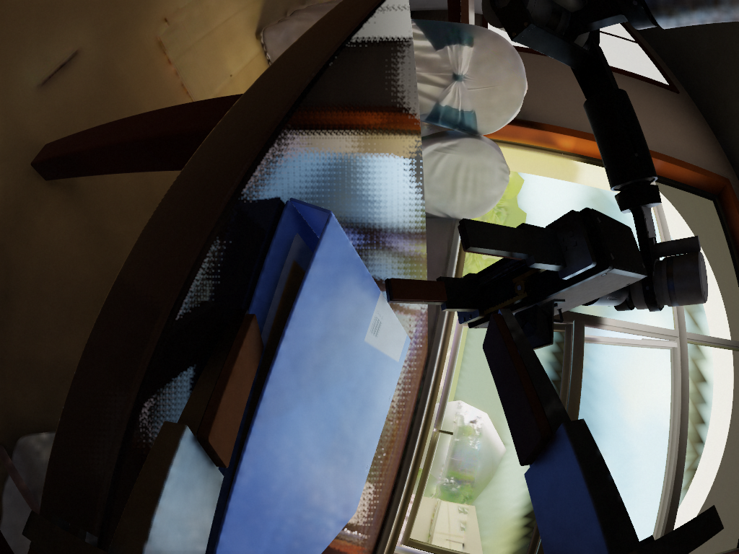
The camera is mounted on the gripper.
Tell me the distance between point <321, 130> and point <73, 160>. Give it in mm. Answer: 522 millimeters
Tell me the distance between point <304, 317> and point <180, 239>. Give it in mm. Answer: 51 millimeters
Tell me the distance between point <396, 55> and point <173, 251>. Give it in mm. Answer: 238 millimeters
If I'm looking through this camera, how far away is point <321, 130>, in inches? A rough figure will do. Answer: 6 inches
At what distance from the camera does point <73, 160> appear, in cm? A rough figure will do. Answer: 38 centimeters
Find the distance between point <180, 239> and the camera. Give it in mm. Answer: 92 millimeters
